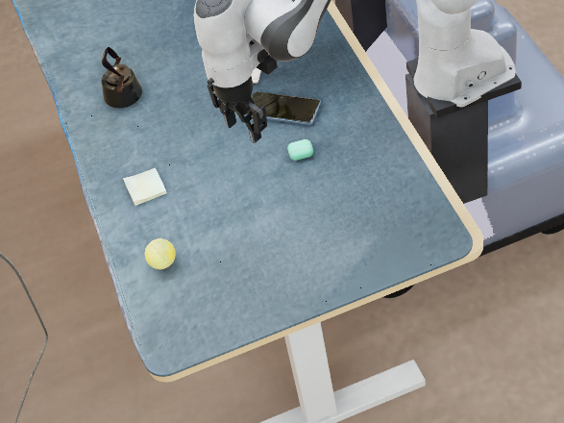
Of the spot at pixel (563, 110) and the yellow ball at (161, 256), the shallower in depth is the yellow ball at (161, 256).
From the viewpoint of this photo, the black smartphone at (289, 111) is 2.68 m away.
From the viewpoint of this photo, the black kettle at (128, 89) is 2.75 m away.
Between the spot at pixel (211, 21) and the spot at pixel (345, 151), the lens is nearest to the spot at pixel (211, 21).
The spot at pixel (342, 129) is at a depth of 2.64 m.
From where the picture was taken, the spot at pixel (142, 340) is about 2.36 m away.
